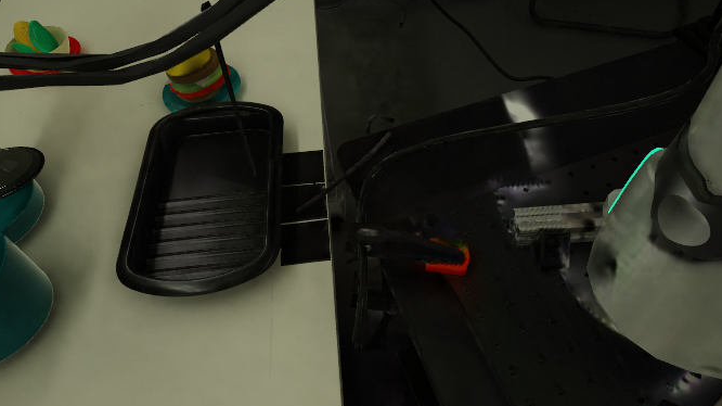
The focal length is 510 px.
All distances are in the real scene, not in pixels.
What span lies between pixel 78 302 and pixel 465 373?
1.201 ft

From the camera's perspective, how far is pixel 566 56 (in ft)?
6.27

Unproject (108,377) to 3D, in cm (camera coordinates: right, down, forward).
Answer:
(-21.7, 15.0, 44.4)

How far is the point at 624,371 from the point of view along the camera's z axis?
382 millimetres

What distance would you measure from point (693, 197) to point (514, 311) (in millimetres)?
183

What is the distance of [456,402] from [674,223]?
0.671 feet

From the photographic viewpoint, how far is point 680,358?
1.105ft

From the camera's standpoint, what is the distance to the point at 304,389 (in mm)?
426

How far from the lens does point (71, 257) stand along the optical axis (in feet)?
1.72

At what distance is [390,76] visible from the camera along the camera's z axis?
1904 millimetres

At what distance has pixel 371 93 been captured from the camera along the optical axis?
1.85m

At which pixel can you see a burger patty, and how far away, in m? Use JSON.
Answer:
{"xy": [188, 78], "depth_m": 0.623}

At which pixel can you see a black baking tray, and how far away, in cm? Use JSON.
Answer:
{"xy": [188, 182], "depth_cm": 57.5}

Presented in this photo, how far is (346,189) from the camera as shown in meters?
1.58

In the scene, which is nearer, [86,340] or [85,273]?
[86,340]

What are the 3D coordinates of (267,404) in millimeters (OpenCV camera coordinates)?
(-77, 165, 421)

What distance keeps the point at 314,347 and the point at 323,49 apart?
5.754ft

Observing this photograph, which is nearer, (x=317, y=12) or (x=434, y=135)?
(x=434, y=135)

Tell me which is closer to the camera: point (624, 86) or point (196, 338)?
point (196, 338)
